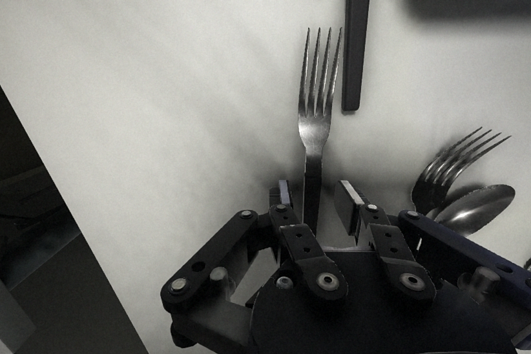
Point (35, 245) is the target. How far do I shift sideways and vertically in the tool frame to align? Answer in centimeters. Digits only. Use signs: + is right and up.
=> (-31.7, -10.9)
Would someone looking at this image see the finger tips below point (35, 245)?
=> no
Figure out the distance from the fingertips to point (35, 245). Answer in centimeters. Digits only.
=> 34.4
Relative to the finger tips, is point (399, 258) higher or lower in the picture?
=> lower
